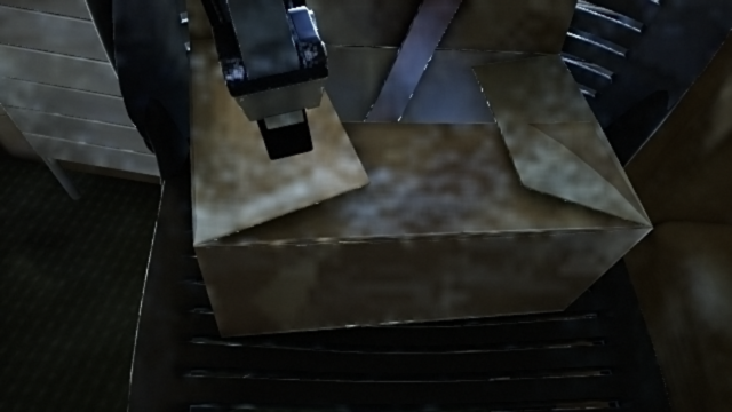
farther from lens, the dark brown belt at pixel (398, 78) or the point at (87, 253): The point at (87, 253)
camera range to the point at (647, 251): 534mm
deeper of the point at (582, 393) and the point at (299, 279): The point at (582, 393)
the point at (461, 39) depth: 379mm
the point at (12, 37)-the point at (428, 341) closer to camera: The point at (428, 341)
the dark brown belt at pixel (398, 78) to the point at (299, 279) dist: 221mm
